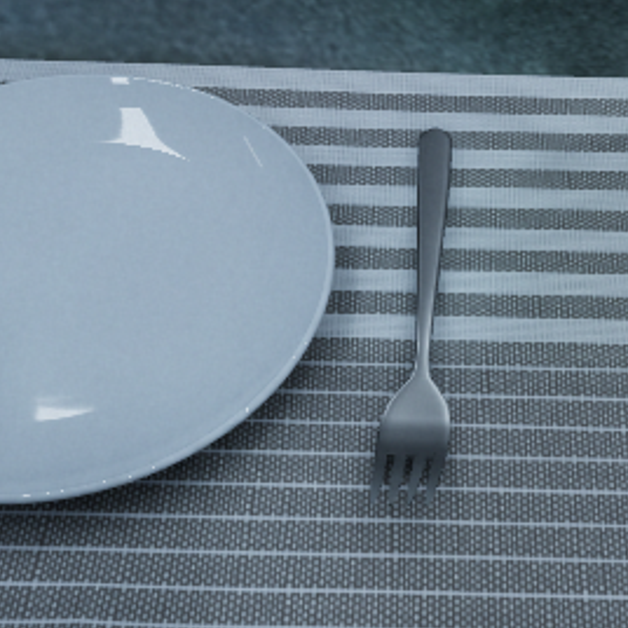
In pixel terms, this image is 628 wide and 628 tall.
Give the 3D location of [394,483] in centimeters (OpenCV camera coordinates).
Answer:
(2.7, 5.6, 37.1)

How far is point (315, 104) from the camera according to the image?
50.9 centimetres

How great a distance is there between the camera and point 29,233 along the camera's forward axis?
0.46m

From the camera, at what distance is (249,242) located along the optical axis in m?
0.45

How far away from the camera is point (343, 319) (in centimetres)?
43.3

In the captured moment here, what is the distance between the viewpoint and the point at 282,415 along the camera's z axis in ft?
1.34

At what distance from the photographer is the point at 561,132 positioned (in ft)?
1.61

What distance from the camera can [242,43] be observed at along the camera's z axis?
1.48 m

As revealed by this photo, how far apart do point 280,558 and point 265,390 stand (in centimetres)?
5.7

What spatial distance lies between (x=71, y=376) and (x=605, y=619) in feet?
0.66

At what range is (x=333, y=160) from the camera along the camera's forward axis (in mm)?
486

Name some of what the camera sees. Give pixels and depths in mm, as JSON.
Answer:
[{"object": "silver metal fork", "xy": [411, 434], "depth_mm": 395}]

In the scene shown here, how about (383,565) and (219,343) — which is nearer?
(383,565)

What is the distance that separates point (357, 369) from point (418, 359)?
23 millimetres

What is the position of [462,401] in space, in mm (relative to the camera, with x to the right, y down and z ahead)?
(54, 32, 407)

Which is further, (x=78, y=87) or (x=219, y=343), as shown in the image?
(x=78, y=87)

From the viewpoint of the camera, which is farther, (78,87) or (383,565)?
(78,87)

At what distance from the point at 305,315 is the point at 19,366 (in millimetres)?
102
